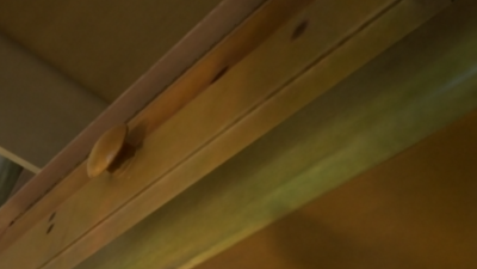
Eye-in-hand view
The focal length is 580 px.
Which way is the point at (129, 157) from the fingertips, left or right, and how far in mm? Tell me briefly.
Looks like 107mm left.
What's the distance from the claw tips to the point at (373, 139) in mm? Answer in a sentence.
It's 55mm.
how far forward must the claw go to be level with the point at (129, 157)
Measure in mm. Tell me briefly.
Approx. 265mm.
